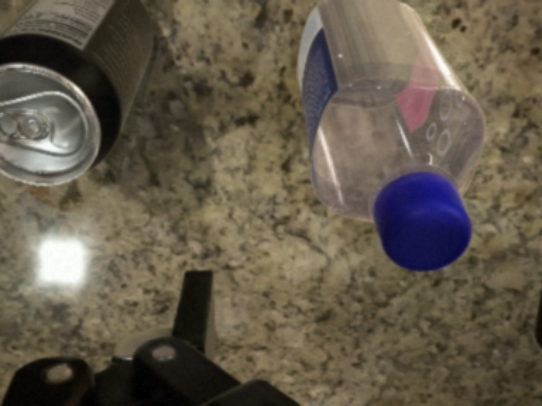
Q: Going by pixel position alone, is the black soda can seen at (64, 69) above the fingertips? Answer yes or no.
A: Yes
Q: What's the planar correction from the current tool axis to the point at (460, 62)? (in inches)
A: right by 3.5, up by 1.6
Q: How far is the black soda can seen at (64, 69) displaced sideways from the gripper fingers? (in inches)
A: left by 4.1
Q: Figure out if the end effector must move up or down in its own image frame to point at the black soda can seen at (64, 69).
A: up
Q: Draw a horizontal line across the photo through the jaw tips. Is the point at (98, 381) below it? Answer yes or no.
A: Yes
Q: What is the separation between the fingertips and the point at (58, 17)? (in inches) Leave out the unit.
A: 6.8
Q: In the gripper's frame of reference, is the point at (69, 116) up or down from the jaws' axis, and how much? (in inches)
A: up by 1.2
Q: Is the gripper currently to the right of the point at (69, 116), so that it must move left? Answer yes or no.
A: Yes
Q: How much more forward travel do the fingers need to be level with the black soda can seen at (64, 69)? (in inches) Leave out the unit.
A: 3.2
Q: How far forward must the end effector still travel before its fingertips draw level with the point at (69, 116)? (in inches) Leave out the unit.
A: 3.4
